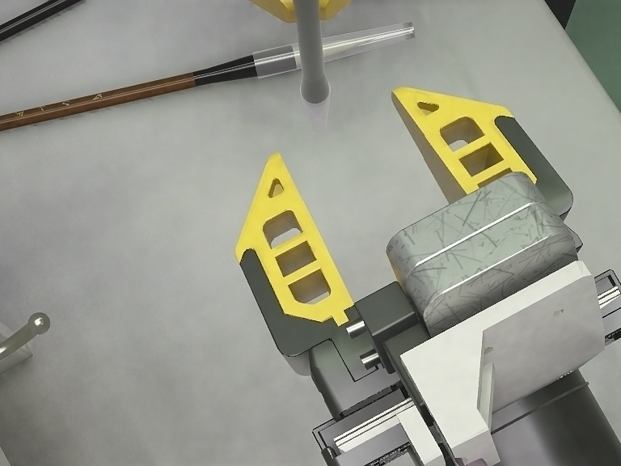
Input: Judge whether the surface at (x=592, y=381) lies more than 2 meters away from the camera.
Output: No
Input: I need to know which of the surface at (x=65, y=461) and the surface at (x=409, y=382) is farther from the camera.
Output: surface at (x=65, y=461)
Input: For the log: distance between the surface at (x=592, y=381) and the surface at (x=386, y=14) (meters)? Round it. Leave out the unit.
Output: 0.23
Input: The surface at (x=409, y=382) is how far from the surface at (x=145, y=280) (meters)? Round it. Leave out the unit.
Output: 0.46
